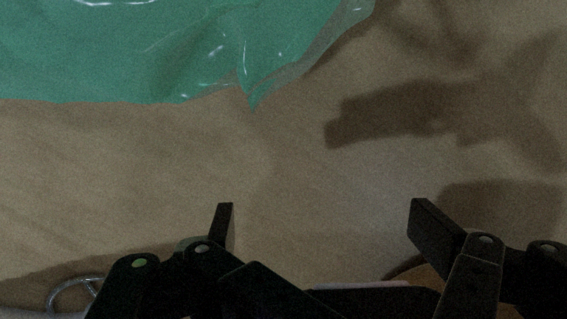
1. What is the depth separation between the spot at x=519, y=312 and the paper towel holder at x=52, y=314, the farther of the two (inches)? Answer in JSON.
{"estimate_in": 8.3}
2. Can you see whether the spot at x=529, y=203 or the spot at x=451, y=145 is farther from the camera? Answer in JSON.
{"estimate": "spot at x=529, y=203"}
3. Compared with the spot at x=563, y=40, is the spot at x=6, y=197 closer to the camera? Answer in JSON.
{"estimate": false}
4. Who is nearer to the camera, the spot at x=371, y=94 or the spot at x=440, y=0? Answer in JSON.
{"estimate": "spot at x=440, y=0"}
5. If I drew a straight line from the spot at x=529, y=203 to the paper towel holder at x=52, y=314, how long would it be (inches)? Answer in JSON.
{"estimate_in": 18.3}
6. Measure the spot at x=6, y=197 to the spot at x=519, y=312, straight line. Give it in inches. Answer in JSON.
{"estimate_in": 12.8}
